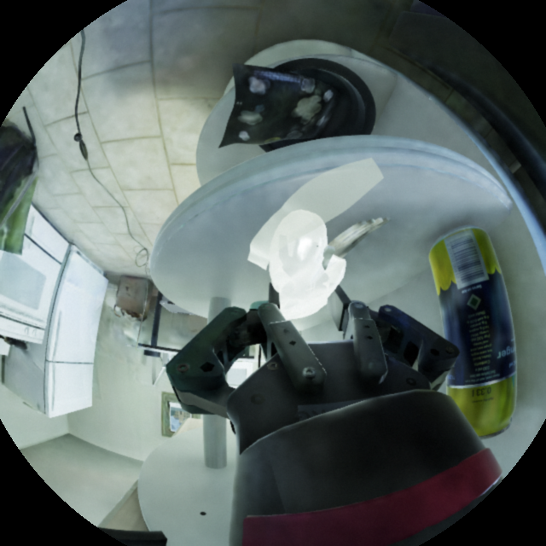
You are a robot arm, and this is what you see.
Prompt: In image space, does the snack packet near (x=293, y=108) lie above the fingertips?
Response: Yes.

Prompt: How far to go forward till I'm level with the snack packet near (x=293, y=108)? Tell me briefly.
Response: 113 mm from the fingertips.

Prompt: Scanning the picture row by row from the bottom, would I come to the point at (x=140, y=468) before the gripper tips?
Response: Yes.

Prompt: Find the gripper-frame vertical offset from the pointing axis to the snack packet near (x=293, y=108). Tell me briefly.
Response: Shift 194 mm up.

